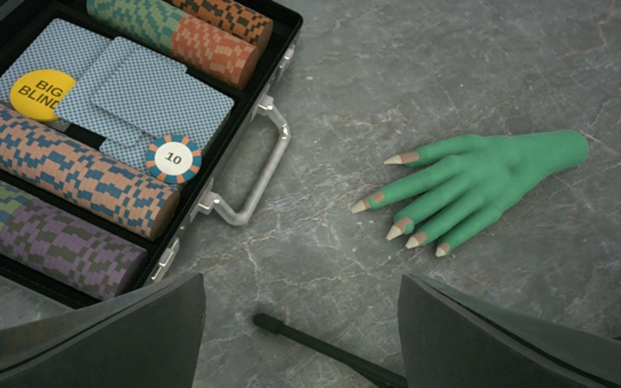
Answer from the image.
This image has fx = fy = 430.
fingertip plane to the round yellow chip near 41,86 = 24.1 cm
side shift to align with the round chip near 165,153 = Left 10.3 cm
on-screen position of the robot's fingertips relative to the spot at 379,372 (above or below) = Above
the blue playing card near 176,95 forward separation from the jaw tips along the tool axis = 25.2 cm
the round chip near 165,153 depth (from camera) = 31.7 cm
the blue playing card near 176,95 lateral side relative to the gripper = Left
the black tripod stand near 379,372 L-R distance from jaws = Right 4.4 cm
